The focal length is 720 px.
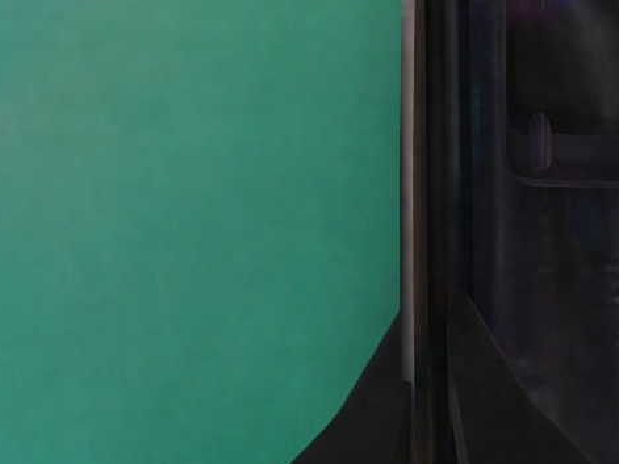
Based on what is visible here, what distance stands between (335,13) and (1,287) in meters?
0.101

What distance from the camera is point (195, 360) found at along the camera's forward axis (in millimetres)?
180

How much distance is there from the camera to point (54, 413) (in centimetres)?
18.6

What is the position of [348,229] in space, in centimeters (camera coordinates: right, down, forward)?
(1.0, -0.1, 17.3)

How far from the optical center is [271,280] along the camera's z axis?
17.6cm

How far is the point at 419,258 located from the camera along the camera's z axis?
0.319ft

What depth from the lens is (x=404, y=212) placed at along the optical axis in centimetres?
8.7

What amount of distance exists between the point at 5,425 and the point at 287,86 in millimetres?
100

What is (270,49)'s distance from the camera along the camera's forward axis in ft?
0.576

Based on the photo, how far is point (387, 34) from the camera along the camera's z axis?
0.170 m

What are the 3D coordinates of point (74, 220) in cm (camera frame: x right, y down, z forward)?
(-5.3, -0.4, 18.5)

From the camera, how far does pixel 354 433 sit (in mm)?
77

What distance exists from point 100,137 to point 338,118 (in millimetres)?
57

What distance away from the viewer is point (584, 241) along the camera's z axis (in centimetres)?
10.1

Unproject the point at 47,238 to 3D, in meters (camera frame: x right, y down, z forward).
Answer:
(-0.059, 0.000, 0.186)
